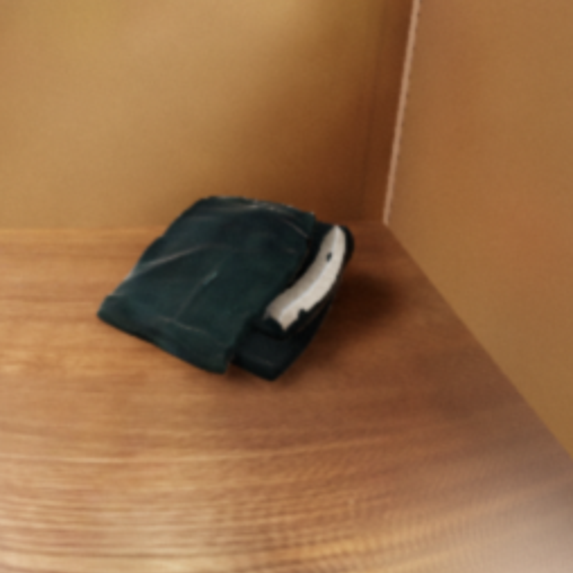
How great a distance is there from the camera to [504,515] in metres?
0.376

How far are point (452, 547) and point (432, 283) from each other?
44.9 cm

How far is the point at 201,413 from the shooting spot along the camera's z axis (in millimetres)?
491

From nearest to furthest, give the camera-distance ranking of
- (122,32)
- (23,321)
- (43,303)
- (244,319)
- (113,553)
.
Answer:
(113,553) < (244,319) < (23,321) < (43,303) < (122,32)

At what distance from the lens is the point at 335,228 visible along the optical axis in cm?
62.7

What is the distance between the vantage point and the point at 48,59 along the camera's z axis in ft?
2.226

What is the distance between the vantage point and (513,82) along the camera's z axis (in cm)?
47.1

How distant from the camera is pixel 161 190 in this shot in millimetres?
828

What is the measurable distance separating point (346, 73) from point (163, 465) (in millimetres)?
658

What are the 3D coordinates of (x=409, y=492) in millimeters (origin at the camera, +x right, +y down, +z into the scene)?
(102, 190, 408)

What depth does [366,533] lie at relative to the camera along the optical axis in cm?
37.4

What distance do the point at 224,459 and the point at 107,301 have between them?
279mm

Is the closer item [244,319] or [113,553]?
[113,553]

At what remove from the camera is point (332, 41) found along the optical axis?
732 mm

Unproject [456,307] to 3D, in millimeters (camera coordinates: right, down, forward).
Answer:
(237, 33, 655)

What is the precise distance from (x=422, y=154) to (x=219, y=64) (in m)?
0.362

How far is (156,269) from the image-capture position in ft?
2.104

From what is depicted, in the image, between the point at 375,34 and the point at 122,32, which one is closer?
the point at 122,32

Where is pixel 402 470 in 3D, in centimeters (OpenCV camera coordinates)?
(10.2, 17.6, 43.1)

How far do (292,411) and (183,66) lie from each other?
0.554m

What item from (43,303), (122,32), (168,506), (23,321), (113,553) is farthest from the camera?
(122,32)

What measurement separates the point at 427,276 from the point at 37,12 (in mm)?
767
